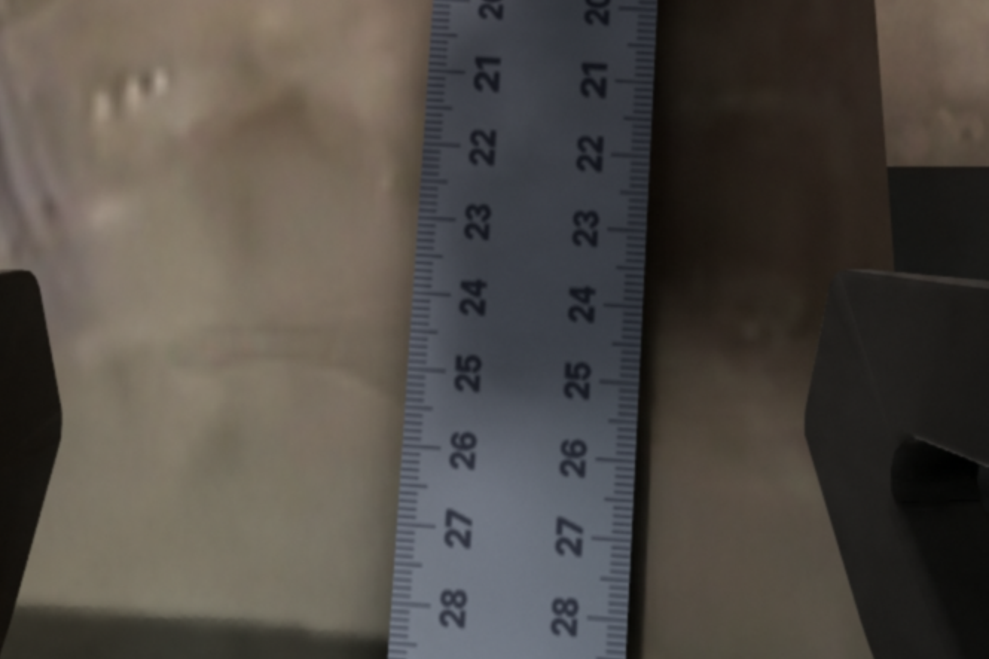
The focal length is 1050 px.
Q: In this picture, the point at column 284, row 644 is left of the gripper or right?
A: Left.
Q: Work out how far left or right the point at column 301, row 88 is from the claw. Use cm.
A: 1.8cm to the left.
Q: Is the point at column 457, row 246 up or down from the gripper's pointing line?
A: Down.
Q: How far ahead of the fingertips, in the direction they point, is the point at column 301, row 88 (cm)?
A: 7.4cm.
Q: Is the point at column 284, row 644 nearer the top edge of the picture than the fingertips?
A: No.
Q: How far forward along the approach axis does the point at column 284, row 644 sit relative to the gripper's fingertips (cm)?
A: 3.5cm.
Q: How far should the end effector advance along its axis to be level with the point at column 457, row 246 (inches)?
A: 2.2in.
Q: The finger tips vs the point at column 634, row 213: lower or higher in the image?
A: Lower.
